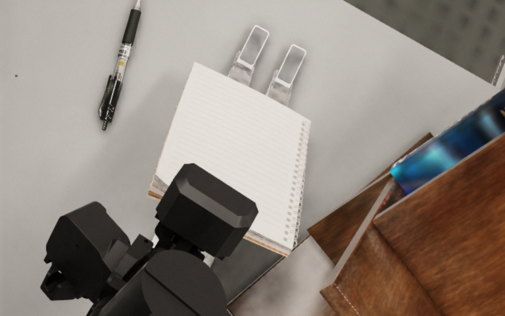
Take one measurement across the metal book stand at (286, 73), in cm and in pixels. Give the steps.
Physical size ≈ 2.3 cm
Edges: (276, 69), (295, 77)
Size in pixels = √((295 − 276)² + (77 − 69)²) = 21 px
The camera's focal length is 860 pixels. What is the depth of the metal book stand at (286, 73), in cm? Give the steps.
Depth = focal length × physical size / size in pixels = 860 × 2.3 / 21 = 94.2 cm
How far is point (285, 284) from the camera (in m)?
0.879
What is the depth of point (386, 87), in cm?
95.0
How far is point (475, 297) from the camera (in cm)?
68.1
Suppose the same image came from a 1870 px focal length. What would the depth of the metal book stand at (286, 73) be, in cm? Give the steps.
Depth = focal length × physical size / size in pixels = 1870 × 2.3 / 21 = 204.8 cm
